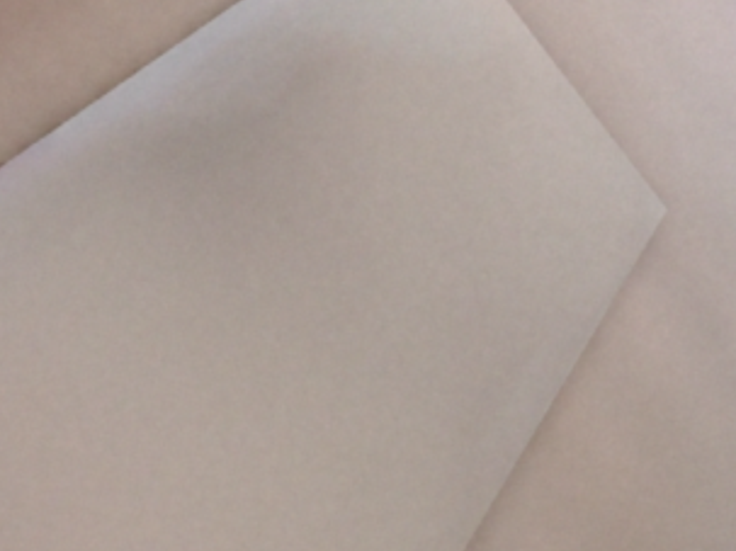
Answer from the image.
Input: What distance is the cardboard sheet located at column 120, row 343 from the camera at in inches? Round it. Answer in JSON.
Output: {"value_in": 13}
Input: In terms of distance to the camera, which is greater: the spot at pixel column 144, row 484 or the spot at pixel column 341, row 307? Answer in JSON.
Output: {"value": "spot at pixel column 341, row 307"}
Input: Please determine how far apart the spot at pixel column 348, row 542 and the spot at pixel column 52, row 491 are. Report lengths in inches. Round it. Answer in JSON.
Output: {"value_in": 3}
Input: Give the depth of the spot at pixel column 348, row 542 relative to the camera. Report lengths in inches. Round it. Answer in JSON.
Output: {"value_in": 14}
